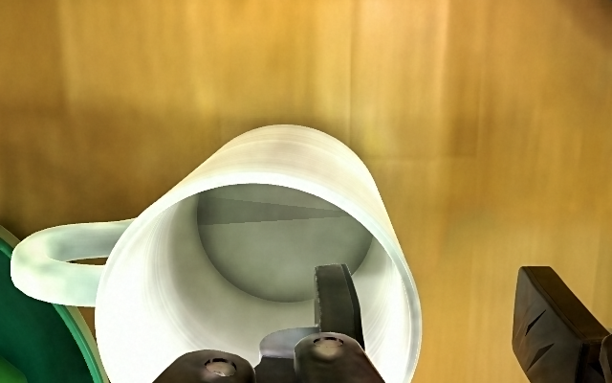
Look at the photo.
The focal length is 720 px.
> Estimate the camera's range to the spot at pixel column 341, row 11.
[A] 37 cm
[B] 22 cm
B
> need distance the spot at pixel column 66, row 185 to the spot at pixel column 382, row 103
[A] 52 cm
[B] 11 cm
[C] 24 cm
B
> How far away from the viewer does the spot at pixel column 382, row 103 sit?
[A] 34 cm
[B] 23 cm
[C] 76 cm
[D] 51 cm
B
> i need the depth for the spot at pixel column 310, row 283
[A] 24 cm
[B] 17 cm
A
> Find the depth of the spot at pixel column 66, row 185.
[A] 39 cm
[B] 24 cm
B
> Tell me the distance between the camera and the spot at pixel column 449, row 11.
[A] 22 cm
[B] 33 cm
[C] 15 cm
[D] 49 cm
A
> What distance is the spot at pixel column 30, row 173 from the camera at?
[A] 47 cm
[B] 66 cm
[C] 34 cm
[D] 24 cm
D
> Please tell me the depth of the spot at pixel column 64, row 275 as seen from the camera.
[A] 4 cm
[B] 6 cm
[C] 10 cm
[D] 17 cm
D
